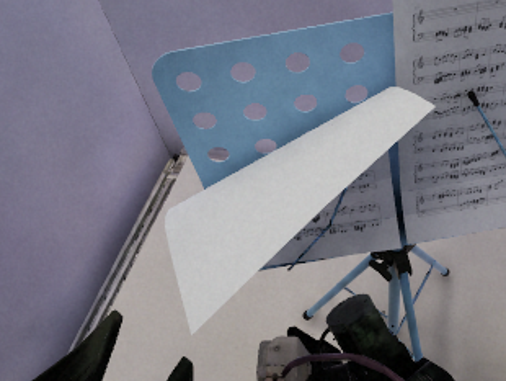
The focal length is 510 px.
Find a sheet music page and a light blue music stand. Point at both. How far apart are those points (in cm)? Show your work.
Sheet music page: pixel (263, 210), depth ~ 35.8 cm
Light blue music stand: pixel (278, 97), depth ~ 41.9 cm
Gap in the image plane ~ 8.2 cm
Depth gap = 41.9 - 35.8 = 6.1 cm
Distance = sqrt(gap in the image plane**2 + depth gap**2) = sqrt(8.2**2 + 6.1**2) = 10.2 cm
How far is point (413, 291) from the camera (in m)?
0.95
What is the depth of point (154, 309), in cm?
97.0
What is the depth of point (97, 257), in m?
1.03
